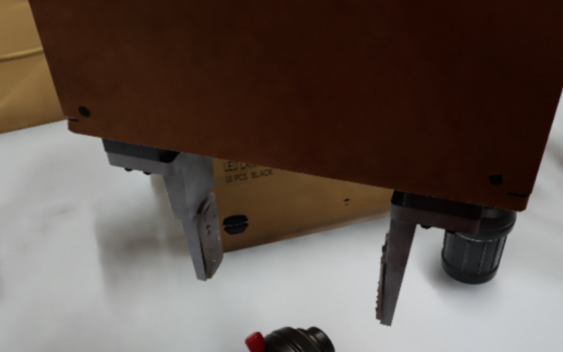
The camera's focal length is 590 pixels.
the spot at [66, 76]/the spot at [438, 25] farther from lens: spot at [66, 76]
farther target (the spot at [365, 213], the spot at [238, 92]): spot at [365, 213]
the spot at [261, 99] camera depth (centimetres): 17.5
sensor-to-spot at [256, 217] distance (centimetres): 37.3
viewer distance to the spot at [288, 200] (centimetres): 37.0
